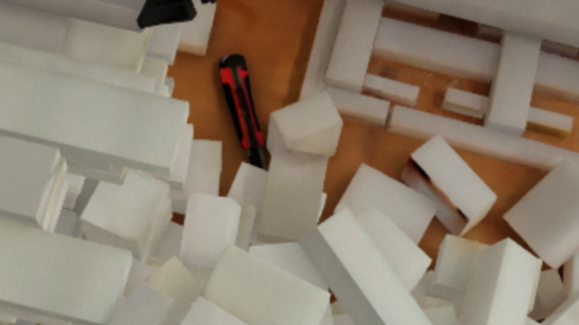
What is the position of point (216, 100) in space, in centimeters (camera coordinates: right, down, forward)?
(-10.2, -8.7, 155.4)

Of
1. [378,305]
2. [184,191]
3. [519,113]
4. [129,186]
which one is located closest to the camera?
[378,305]

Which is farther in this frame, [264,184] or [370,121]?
[370,121]

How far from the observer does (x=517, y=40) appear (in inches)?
61.64

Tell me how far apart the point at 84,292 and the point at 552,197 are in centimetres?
64.6

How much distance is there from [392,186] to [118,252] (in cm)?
46.9

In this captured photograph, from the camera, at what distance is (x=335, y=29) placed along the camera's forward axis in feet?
5.183

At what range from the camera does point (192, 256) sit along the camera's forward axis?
1.208 m

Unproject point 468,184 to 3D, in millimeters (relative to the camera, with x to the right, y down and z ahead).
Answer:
(230, 28, 1444)

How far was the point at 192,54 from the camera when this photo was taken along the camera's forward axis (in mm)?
1579

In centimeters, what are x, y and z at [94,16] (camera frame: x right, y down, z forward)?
(-23.9, -17.9, 135.6)

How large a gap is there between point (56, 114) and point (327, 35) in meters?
0.507

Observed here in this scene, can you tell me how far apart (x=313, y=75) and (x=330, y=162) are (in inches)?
4.93

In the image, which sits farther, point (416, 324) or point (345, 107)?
point (345, 107)

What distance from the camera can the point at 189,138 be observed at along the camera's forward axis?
4.566 feet

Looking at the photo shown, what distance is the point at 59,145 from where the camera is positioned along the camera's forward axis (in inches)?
46.67

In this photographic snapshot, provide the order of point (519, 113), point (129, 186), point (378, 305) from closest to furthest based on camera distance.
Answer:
point (378, 305) < point (129, 186) < point (519, 113)

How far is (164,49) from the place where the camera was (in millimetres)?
1439

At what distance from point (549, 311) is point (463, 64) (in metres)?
0.367

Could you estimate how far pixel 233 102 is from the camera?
60.50 inches

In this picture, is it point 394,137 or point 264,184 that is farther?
point 394,137

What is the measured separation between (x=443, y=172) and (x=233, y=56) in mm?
341

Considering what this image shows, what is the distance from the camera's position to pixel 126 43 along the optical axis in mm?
1397
